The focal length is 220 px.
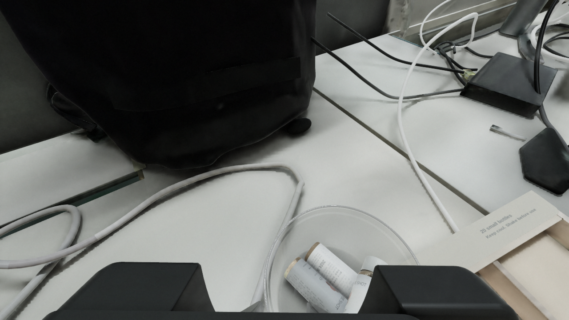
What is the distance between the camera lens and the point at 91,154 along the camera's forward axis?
1.111ft

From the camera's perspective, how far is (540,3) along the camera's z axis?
0.561 meters

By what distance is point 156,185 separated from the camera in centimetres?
30.1

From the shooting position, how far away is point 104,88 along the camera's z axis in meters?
0.264

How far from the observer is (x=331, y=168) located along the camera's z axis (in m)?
0.319

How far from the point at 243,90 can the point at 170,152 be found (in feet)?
0.400

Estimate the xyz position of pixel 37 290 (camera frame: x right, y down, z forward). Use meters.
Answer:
(-0.242, 0.127, 0.219)

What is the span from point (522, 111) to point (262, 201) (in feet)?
1.543

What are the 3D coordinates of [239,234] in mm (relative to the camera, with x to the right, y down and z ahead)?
(-51, 85, 255)

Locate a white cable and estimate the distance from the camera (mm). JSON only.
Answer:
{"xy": [59, 208], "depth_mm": 272}

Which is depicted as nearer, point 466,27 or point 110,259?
point 110,259

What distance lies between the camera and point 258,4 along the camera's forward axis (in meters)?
0.269

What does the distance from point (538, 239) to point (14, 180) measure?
0.636m

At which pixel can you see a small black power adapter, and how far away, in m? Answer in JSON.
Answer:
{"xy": [554, 177], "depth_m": 0.296}

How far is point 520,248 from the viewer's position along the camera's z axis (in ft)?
0.740

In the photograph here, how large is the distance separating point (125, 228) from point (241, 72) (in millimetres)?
229

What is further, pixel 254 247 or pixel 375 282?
pixel 254 247

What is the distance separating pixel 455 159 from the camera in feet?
1.077

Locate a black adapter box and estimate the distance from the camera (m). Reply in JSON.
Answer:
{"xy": [506, 89], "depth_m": 0.402}

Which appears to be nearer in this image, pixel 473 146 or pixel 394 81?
pixel 473 146
